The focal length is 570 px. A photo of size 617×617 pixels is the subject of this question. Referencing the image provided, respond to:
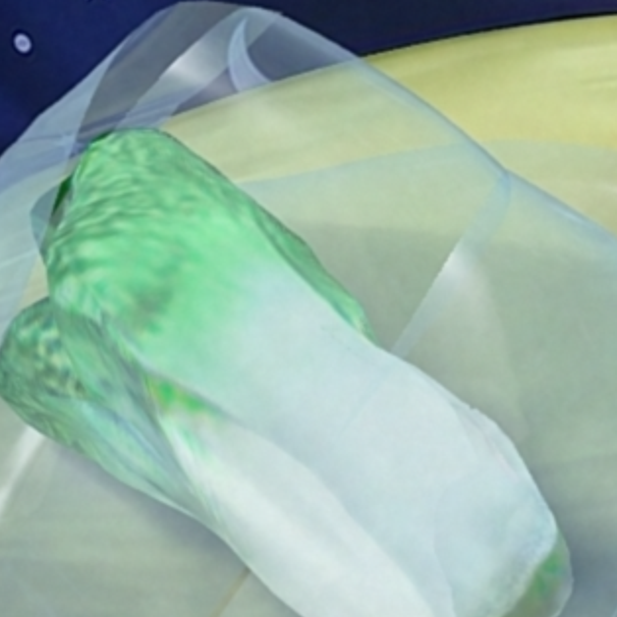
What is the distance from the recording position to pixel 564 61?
268mm

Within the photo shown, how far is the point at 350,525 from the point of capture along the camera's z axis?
112 mm

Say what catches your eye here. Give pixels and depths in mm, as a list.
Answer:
- cabbage (285, 505): 104 mm

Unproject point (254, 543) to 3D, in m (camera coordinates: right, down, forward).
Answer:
(-0.011, 0.043, 0.101)

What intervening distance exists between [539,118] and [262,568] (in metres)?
0.232

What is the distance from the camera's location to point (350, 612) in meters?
0.095

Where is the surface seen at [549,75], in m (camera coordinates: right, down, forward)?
(0.121, -0.125, 0.264)

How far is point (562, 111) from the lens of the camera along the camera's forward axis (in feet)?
0.796

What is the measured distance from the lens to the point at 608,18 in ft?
0.936

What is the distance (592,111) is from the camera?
0.236 metres

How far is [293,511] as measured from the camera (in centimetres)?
10.4

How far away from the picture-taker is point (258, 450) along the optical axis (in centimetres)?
11.6
